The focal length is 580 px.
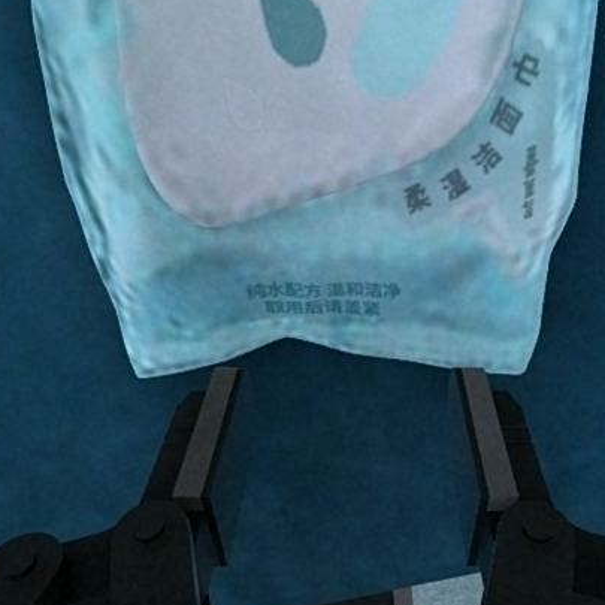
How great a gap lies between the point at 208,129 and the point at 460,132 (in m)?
0.049

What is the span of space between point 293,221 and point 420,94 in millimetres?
37

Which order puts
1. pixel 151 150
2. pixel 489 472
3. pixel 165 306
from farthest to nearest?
pixel 165 306 > pixel 151 150 > pixel 489 472

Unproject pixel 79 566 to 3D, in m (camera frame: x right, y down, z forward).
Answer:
(-0.036, 0.043, 0.097)

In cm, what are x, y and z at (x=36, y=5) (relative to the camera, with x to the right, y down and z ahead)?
(-5.4, -6.1, 13.1)

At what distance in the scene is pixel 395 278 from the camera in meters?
0.133

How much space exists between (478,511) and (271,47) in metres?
0.092

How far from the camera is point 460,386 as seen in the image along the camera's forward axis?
4.70 inches

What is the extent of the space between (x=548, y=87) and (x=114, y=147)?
0.293 ft

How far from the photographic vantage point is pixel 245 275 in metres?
0.136

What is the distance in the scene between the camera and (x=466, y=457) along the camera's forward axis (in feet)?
0.358

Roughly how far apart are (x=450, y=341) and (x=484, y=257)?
0.024 metres

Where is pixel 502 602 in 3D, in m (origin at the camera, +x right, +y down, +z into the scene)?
(0.029, 0.044, 0.080)

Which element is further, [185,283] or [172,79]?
[185,283]

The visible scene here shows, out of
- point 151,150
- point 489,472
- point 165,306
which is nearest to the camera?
point 489,472

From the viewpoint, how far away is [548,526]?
8.8 cm

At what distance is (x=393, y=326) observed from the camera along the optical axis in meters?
0.144

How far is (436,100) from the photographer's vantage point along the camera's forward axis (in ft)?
0.367

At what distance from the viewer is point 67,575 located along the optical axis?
0.094 metres

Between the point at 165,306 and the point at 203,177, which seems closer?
the point at 203,177

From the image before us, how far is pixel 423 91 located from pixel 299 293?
0.052m

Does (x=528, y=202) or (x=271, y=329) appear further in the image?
(x=271, y=329)

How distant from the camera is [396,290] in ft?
0.443
